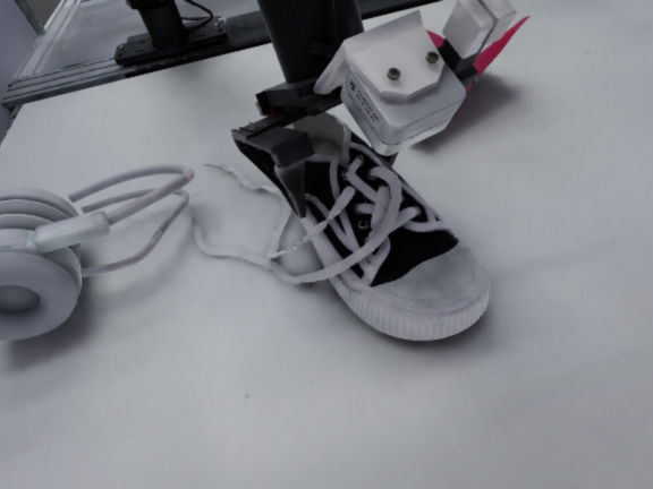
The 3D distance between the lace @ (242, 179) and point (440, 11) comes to 48.2 cm.
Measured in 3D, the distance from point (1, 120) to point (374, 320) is 72.8 cm.
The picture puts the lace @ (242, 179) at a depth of 41.2 cm.
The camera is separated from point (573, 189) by 34.7 cm.
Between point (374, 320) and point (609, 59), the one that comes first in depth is point (374, 320).
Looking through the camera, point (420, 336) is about 25.9 cm away.
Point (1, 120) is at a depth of 62.5 cm.
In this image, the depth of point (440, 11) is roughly 63.1 cm.
